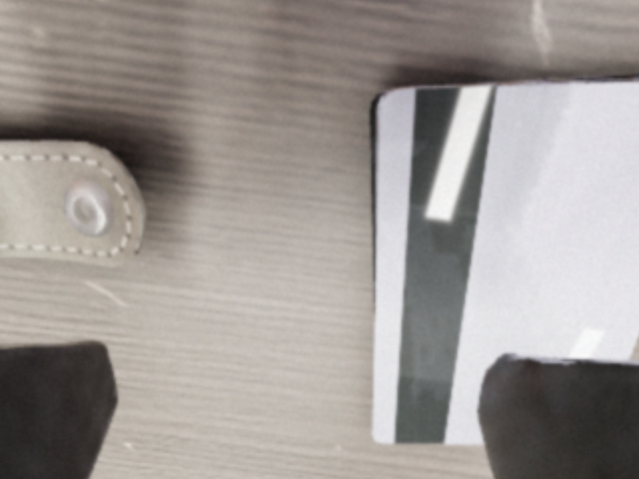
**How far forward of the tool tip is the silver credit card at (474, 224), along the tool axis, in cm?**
2.2

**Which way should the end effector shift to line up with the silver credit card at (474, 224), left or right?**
right

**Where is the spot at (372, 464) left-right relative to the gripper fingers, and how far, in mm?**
right by 17

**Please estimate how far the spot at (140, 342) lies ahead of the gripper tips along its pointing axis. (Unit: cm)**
2.9

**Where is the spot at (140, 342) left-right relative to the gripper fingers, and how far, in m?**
left by 0.038

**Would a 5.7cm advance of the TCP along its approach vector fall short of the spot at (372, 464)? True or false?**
False.

